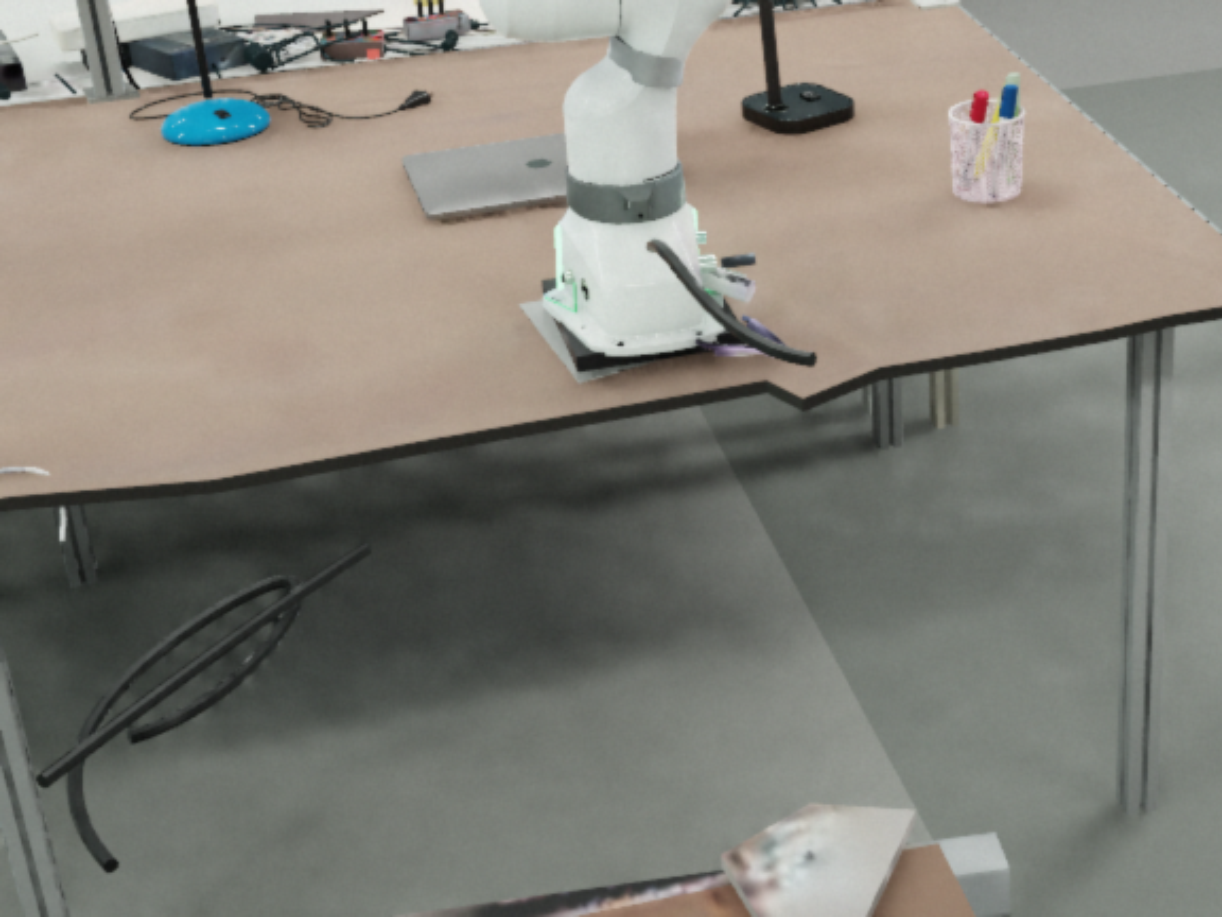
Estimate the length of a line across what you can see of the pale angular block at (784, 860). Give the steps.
True span ≈ 12.0 cm
Edges: (721, 860), (897, 860)
Span in pixels = 897 - 721 = 176 px
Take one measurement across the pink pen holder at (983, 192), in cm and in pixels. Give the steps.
True span ≈ 8.2 cm
Edges: (950, 150), (1022, 153)
Span in pixels = √((1022 - 950)² + (153 - 150)²) = 72 px
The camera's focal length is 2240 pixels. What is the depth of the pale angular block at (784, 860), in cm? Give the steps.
Distance from the camera = focal length · true span / span in pixels = 2240 · 12.0 / 176 = 152.7 cm
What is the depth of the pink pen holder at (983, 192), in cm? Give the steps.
Distance from the camera = focal length · true span / span in pixels = 2240 · 8.2 / 72 = 255.1 cm
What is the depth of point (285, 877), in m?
2.69
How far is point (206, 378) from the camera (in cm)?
225.4
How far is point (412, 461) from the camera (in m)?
3.64
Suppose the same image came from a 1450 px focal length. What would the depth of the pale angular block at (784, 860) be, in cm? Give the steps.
Distance from the camera = focal length · true span / span in pixels = 1450 · 12.0 / 176 = 98.9 cm
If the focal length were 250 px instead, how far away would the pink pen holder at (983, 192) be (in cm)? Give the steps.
Distance from the camera = focal length · true span / span in pixels = 250 · 8.2 / 72 = 28.5 cm
